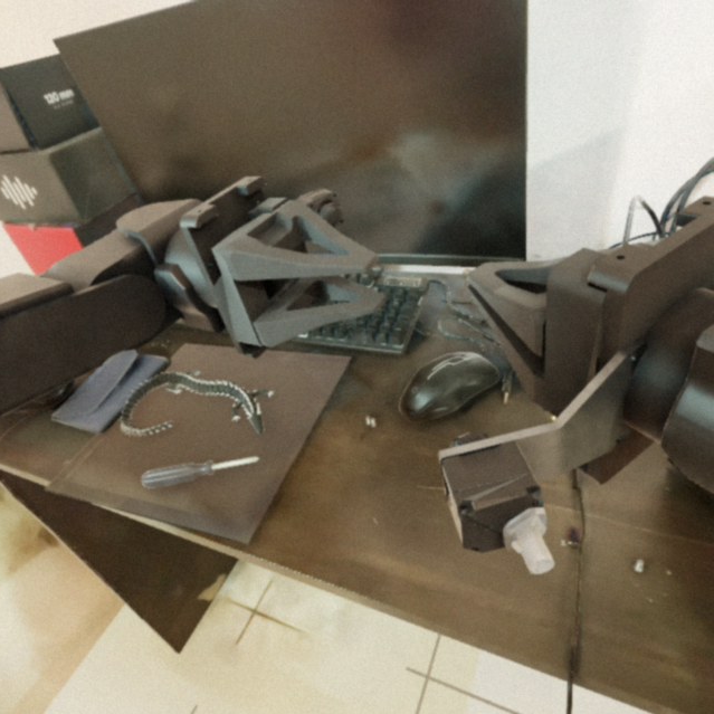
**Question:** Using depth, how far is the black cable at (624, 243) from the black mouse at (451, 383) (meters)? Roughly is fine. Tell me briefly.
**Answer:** It comes to 0.21 metres.

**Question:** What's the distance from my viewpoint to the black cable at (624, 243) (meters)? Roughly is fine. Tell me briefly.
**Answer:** I'd say 0.46 metres.

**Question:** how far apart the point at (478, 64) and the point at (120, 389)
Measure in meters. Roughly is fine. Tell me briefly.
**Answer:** Estimated: 0.59 metres.

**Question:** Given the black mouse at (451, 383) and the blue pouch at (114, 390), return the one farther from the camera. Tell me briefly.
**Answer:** The blue pouch is deeper.

